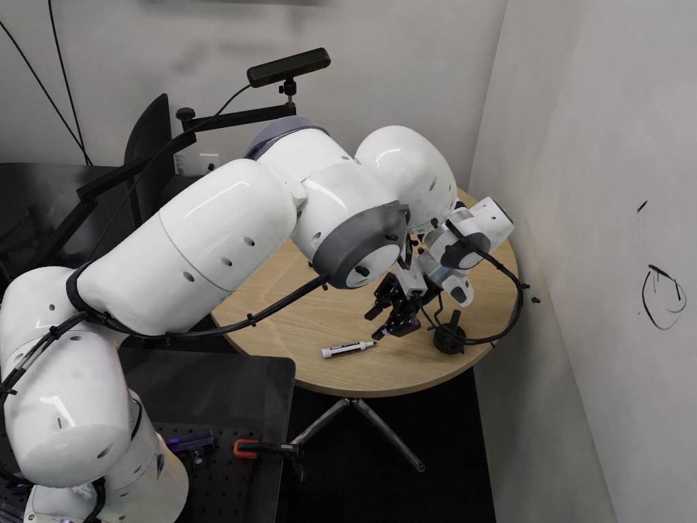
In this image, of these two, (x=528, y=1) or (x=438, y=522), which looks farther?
(x=438, y=522)

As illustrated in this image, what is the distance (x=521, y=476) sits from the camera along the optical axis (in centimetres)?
138.3

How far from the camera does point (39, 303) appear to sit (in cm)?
56.9

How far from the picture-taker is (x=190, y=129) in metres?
1.145

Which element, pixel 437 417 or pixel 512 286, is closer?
pixel 512 286

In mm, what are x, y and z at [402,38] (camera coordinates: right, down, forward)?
(162, -665, 1690)

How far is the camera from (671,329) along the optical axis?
71.9cm

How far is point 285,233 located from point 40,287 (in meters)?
0.261

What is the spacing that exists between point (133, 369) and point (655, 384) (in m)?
0.855

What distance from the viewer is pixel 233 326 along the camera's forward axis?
0.557 meters

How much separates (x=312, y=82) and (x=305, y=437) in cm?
111.1

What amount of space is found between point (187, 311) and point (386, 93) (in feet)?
4.707

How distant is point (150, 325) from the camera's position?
53.6 cm

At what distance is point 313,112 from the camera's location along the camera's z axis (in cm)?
187.7

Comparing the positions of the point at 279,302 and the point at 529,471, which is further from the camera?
the point at 529,471

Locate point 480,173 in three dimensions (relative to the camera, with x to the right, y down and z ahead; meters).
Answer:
(0.439, -0.292, 1.879)

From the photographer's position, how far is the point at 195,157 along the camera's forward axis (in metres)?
2.018
